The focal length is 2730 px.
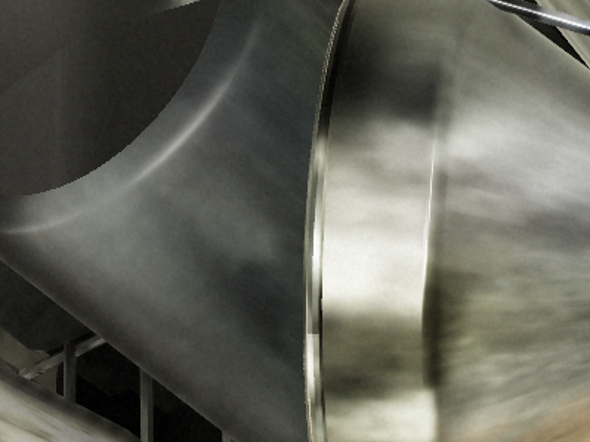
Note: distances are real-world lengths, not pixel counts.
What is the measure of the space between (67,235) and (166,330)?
0.033 metres

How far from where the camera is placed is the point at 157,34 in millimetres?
496

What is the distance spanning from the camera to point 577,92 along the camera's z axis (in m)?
0.419

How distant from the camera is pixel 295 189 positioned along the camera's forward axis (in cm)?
49.7

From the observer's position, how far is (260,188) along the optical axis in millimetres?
493

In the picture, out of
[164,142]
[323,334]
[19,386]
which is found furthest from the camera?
[19,386]

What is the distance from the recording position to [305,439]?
21.41 inches

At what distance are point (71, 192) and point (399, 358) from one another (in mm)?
113

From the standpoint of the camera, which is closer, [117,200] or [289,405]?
[117,200]

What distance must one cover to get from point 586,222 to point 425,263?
0.093 feet

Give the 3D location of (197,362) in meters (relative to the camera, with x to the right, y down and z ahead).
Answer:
(-0.019, 0.027, 0.524)

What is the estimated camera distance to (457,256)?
0.396 m

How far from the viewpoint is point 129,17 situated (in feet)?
1.654

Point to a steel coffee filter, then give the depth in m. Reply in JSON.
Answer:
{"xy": [481, 383], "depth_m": 0.400}

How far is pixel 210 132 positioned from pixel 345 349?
96mm

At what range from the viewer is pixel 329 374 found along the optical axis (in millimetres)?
397

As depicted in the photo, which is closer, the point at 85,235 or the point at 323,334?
the point at 323,334

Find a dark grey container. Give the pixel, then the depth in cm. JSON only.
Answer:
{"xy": [56, 154], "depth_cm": 49.7}

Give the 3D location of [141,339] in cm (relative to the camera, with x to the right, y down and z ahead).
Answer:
(-2.9, 2.3, 52.1)
